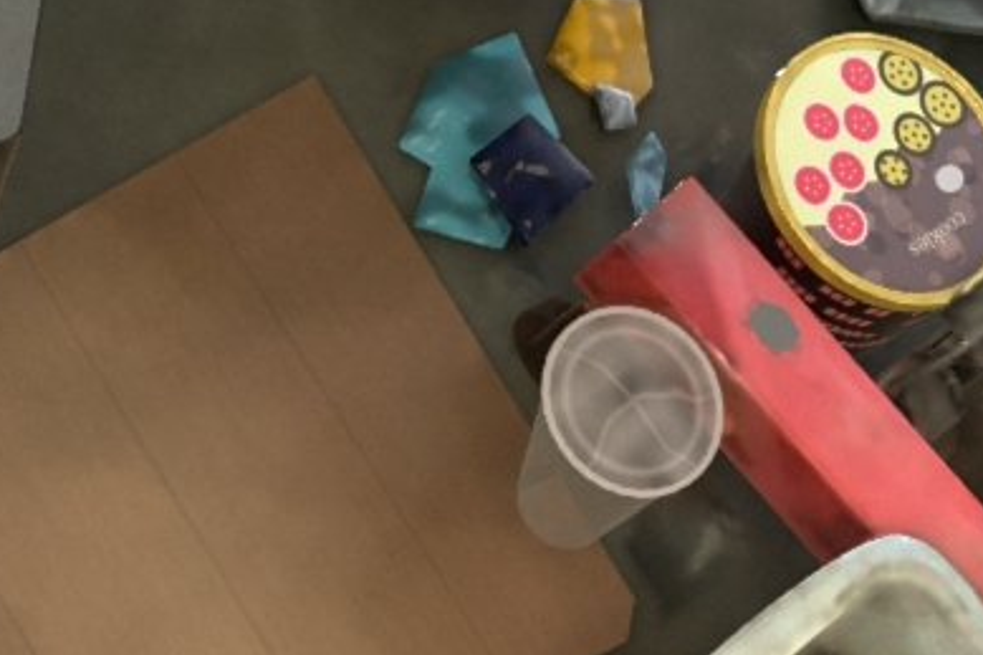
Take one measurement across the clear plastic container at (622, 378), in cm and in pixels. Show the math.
True span ≈ 9.2 cm
Edge pixels: (538, 414), (714, 454)
Apparent span = √((714 − 538)² + (454 − 414)²) = 180 px
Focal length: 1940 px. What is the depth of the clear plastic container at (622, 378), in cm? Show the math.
Distance = focal length × true span / apparent span = 1940 × 9.2 / 180 = 99.2 cm
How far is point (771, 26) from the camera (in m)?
1.311
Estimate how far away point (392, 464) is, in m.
1.094
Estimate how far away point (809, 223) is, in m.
1.062
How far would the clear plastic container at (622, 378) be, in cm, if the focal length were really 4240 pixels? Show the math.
Distance = focal length × true span / apparent span = 4240 × 9.2 / 180 = 216.7 cm
